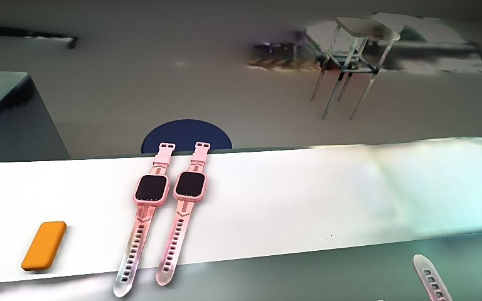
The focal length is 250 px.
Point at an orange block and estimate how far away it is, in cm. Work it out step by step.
Position in the image: (42, 241)
Opposite edges: (32, 240), (56, 252)
Size in the image = sqrt((56 - 32)^2 + (252 - 240)^2) = 27 px
Actual size ≈ 3.1 cm
Depth = focal length * actual size / size in the image = 250 * 3.1 / 27 = 28.7 cm
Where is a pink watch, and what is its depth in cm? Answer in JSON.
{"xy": [417, 260], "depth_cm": 25.4}
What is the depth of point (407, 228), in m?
0.373
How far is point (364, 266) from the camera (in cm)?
32.8
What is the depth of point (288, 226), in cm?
35.3
